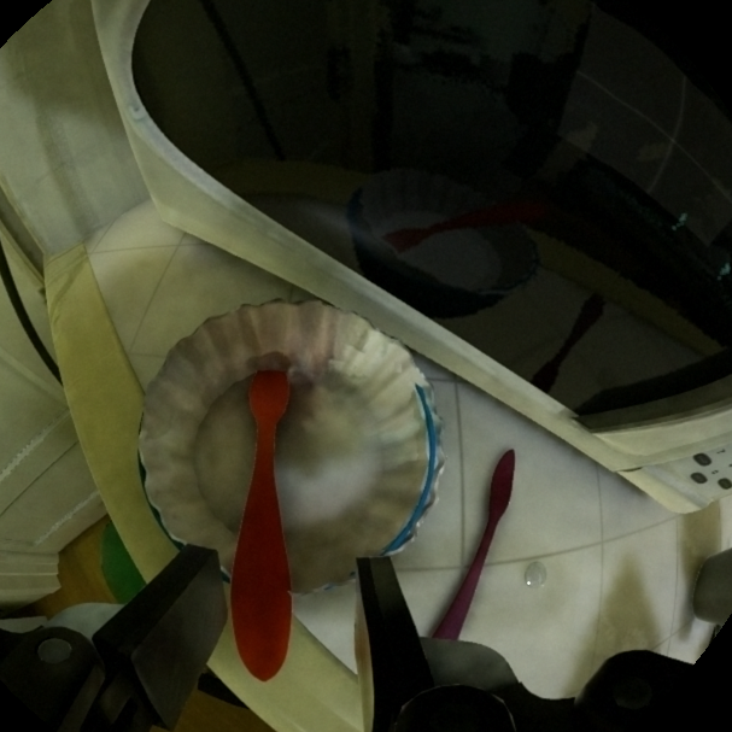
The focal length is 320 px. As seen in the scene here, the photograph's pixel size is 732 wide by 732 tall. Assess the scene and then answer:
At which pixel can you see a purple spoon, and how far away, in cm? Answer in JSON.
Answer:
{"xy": [456, 618], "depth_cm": 12.1}

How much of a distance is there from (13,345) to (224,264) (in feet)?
0.99

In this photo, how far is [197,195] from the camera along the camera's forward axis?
0.494 ft

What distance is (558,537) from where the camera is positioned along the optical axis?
0.15m

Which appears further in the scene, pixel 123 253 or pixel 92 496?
pixel 92 496

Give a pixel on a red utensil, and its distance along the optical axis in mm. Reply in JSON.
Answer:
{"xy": [270, 636], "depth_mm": 71}

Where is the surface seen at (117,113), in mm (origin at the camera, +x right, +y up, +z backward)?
(-222, 235, -162)

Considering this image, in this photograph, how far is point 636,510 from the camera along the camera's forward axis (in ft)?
0.52

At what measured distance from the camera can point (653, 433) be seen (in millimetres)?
92

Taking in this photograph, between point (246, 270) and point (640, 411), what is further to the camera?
point (246, 270)

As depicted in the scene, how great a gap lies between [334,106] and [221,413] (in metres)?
0.14

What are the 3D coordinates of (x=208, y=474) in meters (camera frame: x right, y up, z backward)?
(-0.073, -0.051, -0.131)

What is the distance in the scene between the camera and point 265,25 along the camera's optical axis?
59mm

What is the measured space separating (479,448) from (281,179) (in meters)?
0.17

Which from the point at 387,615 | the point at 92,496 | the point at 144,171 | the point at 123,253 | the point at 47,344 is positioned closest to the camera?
the point at 387,615

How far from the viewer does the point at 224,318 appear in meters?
0.12

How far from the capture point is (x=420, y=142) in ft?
0.26

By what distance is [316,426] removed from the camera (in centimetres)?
15.0

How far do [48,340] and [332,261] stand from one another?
0.38 m
